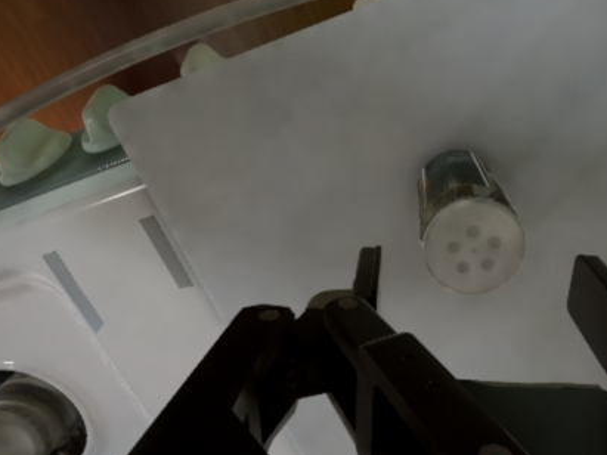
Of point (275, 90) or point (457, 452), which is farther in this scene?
point (275, 90)

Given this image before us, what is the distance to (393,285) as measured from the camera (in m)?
0.289

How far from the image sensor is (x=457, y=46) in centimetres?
23.4

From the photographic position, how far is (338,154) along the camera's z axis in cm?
26.6

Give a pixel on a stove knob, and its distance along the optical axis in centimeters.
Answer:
(39, 151), 37.3 centimeters

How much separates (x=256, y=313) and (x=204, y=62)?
247 mm

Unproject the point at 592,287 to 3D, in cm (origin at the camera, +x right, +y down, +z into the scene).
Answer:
(8.8, 1.8, 13.5)

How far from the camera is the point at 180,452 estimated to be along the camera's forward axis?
0.264ft

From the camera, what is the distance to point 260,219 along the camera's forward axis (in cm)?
28.9

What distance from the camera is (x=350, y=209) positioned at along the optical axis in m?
0.276

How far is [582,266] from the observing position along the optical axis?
144 millimetres

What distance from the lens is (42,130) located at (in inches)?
15.26

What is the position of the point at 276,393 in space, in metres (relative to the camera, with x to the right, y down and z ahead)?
(-0.006, 0.040, 0.119)

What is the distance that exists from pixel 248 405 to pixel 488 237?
0.114 m

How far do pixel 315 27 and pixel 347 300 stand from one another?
171mm

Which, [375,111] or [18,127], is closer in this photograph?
[375,111]

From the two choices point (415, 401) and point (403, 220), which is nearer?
point (415, 401)

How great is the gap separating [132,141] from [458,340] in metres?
0.222
